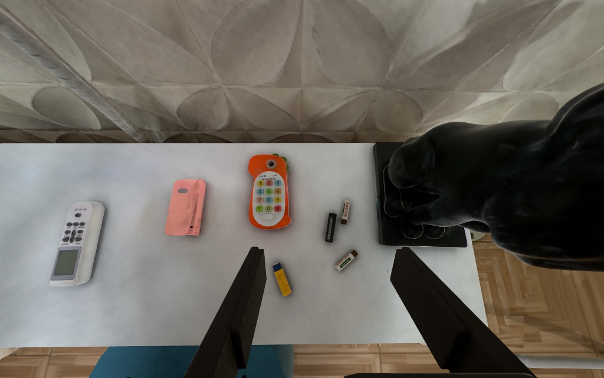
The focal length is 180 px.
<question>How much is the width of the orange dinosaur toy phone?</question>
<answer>Roughly 6.1 cm.</answer>
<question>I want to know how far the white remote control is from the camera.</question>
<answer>Roughly 27.6 cm from the viewpoint.</answer>
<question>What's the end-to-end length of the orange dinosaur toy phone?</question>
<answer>Probably 13.0 cm.</answer>
